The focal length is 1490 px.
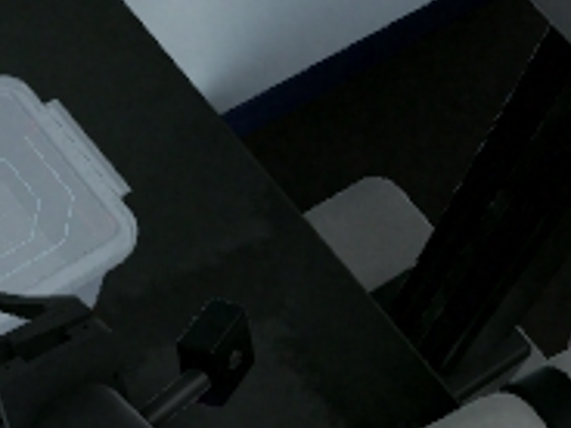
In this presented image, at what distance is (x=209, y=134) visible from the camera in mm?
1025

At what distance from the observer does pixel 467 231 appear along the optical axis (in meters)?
1.461

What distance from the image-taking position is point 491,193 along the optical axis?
4.592 ft

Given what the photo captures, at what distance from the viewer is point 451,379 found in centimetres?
162.6

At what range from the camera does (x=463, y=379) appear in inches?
64.14

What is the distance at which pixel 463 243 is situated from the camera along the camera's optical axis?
4.841 feet

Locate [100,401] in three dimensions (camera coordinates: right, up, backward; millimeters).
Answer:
(-90, -91, -716)

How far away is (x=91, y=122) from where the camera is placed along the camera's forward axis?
3.317 feet

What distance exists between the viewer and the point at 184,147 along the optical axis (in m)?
1.016

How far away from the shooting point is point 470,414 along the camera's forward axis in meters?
0.663
